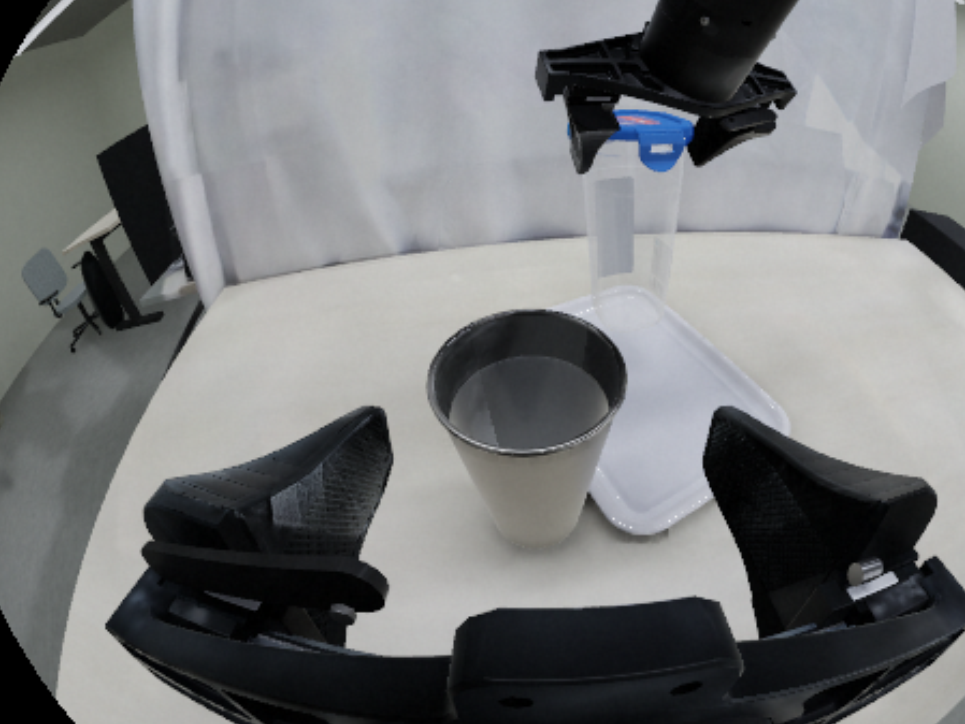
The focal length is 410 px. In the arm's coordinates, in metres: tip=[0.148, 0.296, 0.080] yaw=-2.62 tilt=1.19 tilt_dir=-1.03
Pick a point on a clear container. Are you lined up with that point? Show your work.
Clear container: at (617, 211)
Going straight down, the gripper lands at: (550, 587)
Error right in the image ≈ 0.053 m
Error up in the image ≈ 0.194 m
Image right, in the arm's axes = (cos(yaw), sin(yaw)) = (cos(-2.62), sin(-2.62)) = (-0.867, -0.498)
Image up, in the arm's axes = (-sin(yaw), cos(yaw)) = (0.498, -0.867)
Move = error right * image right + error up * image up = 0.053 * (-0.867, -0.498) + 0.194 * (0.498, -0.867) = (0.051, -0.195) m
New position = tip + move = (0.148, 0.296) + (0.051, -0.195) = (0.199, 0.101) m
Length of the move = sqrt(0.051^2 + (-0.195)^2) = 0.202 m
Lined up (within 0.02 m)? 0.202 >= 0.02, so no
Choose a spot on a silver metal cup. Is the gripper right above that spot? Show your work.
Silver metal cup: at (501, 398)
Going straight down, the gripper lands at: (550, 587)
Error right in the image ≈ -0.023 m
Error up in the image ≈ 0.066 m
Image right, in the arm's axes = (cos(yaw), sin(yaw)) = (cos(-2.62), sin(-2.62)) = (-0.867, -0.498)
Image up, in the arm's axes = (-sin(yaw), cos(yaw)) = (0.498, -0.867)
Move = error right * image right + error up * image up = -0.023 * (-0.867, -0.498) + 0.066 * (0.498, -0.867) = (0.053, -0.046) m
New position = tip + move = (0.148, 0.296) + (0.053, -0.046) = (0.201, 0.250) m
Length of the move = sqrt(0.053^2 + (-0.046)^2) = 0.070 m
Lined up (within 0.02 m)? 0.070 >= 0.02, so no
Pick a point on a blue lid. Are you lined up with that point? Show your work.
Blue lid: at (658, 127)
Going straight down, the gripper lands at: (550, 587)
Error right in the image ≈ 0.076 m
Error up in the image ≈ 0.192 m
Image right, in the arm's axes = (cos(yaw), sin(yaw)) = (cos(-2.62), sin(-2.62)) = (-0.867, -0.498)
Image up, in the arm's axes = (-sin(yaw), cos(yaw)) = (0.498, -0.867)
Move = error right * image right + error up * image up = 0.076 * (-0.867, -0.498) + 0.192 * (0.498, -0.867) = (0.030, -0.204) m
New position = tip + move = (0.148, 0.296) + (0.030, -0.204) = (0.178, 0.092) m
Length of the move = sqrt(0.030^2 + (-0.204)^2) = 0.206 m
Lined up (within 0.02 m)? 0.206 >= 0.02, so no
